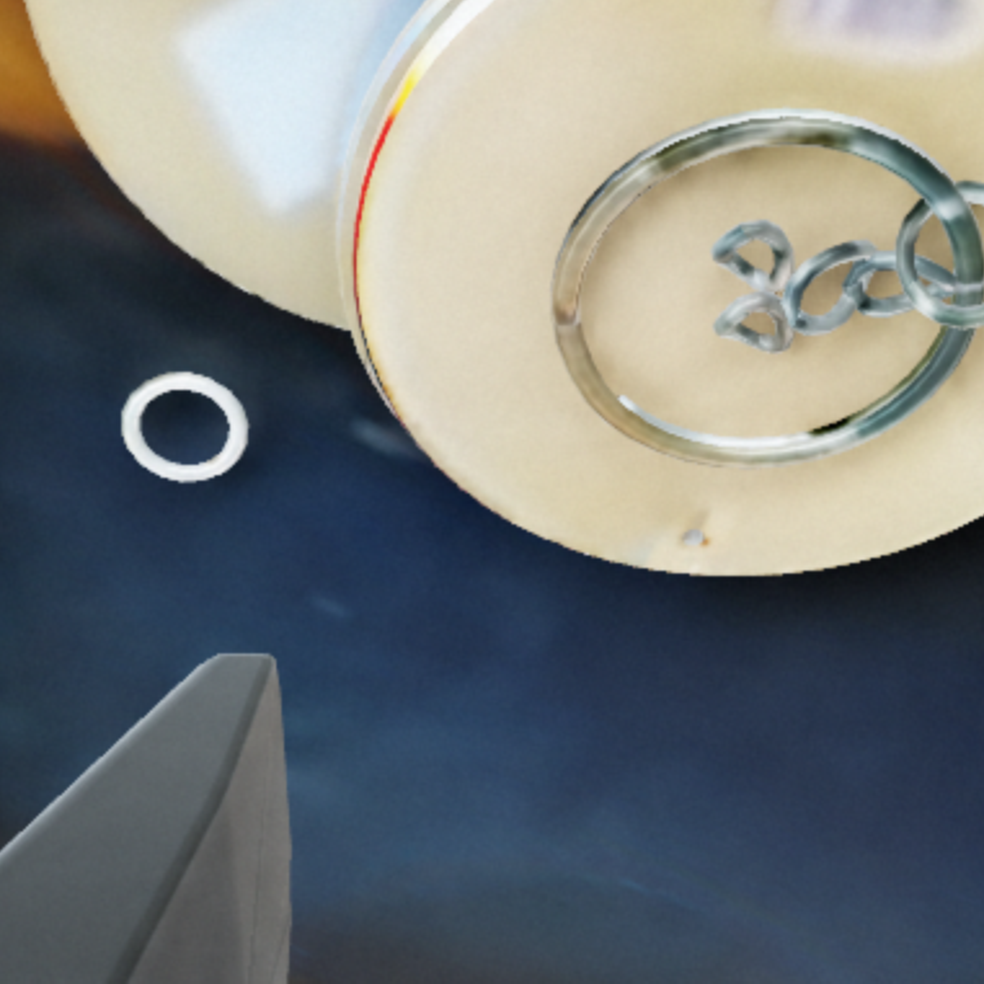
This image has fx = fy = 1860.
Input: Which is farther out, the silver key ring at (791,125) or the small jump ring at (236,419)?
Output: the small jump ring
Input: What distance is there between the silver key ring at (791,125) and the small jump ring at (236,419)? Round it.
Output: approximately 4 centimetres
